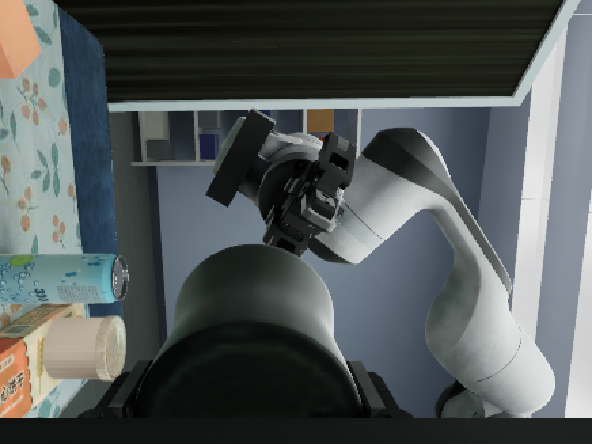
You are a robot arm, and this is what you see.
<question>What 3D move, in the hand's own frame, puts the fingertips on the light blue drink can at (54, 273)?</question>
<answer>21.6 cm to the left; 3.5 cm down; 26.5 cm forward</answer>
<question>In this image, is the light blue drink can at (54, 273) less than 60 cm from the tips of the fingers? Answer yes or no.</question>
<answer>Yes</answer>
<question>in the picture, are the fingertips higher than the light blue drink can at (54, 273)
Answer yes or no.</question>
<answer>No</answer>
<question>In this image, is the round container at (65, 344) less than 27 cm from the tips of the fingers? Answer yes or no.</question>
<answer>No</answer>
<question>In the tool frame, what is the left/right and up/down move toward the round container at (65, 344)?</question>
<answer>23.1 cm to the left; 13.3 cm down</answer>
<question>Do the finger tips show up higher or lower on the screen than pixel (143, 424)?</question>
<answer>Higher</answer>
